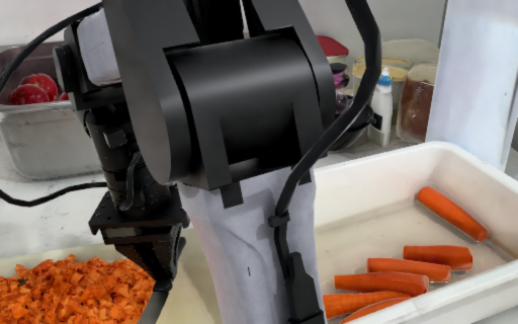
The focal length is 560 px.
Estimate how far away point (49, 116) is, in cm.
86.3
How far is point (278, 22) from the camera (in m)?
0.282
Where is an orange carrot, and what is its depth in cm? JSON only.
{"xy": [465, 220], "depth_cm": 78.6}
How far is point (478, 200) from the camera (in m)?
0.793
